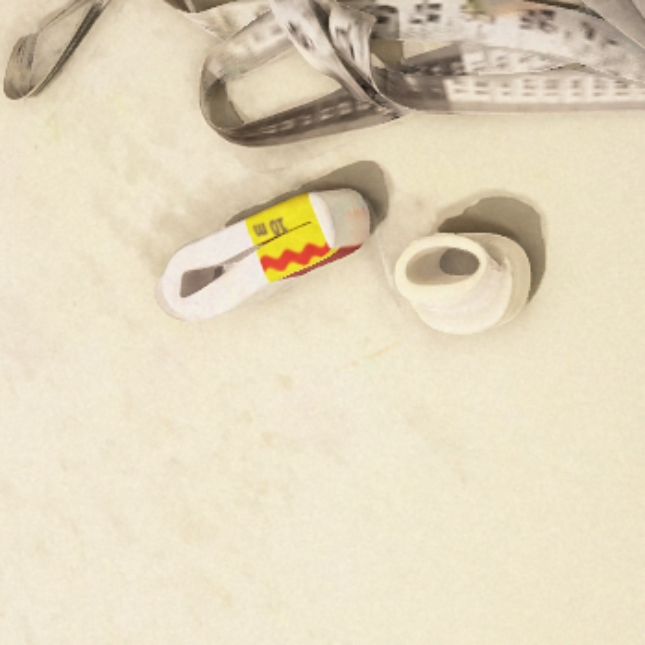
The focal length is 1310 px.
The Euclidean distance from the measuring tape @ (509, 63) to the white elastic pack @ (248, 261) measures 146mm.
The small white tape roll measures 61mm across.
The longest measurement of the white elastic pack is around 110mm.
By my estimate, the small white tape roll is 558mm from the camera.
